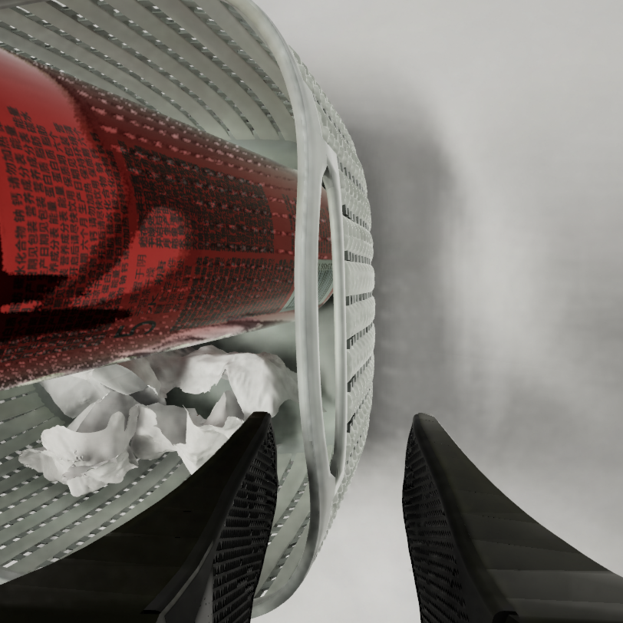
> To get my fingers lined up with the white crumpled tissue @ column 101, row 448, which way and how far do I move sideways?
I'd say 9.2 cm left.
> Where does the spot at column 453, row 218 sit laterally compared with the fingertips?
Looks like 3.7 cm right.
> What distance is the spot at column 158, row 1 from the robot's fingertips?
I'd put it at 10.7 cm.
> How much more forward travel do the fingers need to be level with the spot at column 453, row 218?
The spot at column 453, row 218: 8.4 cm.
